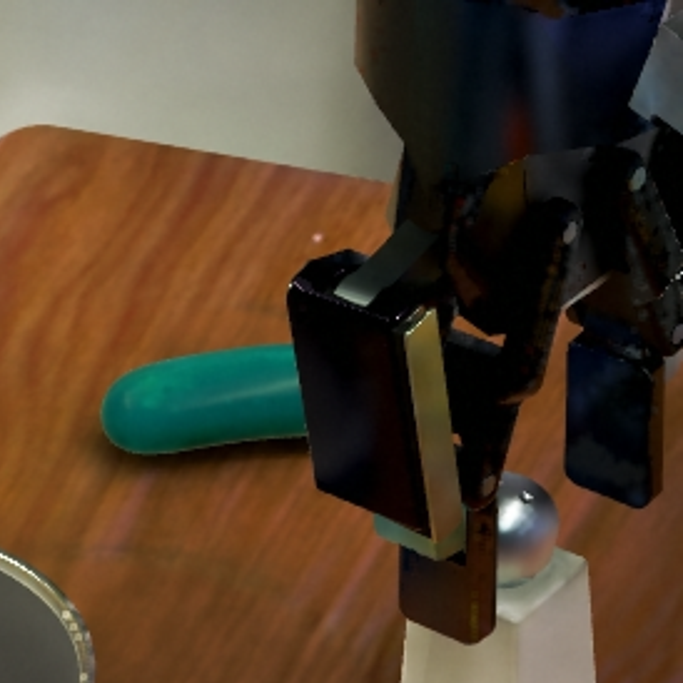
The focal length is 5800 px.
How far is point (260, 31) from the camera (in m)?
3.094
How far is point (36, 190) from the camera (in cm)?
152.8
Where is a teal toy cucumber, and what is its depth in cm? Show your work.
Location: (218, 382)
Endpoints: (194, 354), (206, 446)
Size in pixels = √((206 − 194)² + (446 − 354)²) = 93 px
Real size ≈ 2.3 cm
Depth = focal length × real size ÷ size in pixels = 5800 × 2.3 ÷ 93 = 143.4 cm
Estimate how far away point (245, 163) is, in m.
1.534
